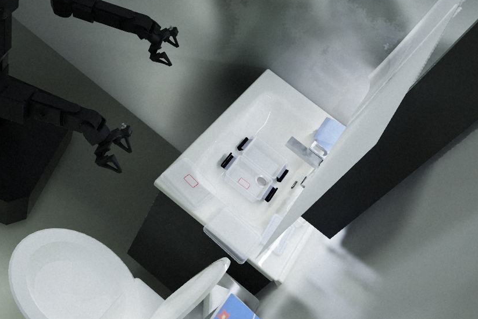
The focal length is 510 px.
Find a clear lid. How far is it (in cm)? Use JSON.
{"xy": [246, 243], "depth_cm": 157.7}
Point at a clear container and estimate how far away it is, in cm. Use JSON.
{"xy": [241, 169], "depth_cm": 194.1}
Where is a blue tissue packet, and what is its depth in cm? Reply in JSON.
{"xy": [229, 316], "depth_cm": 147.0}
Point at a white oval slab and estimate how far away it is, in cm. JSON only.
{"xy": [193, 289], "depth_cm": 149.4}
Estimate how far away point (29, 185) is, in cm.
212.2
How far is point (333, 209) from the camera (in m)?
1.26
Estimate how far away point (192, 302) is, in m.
1.38
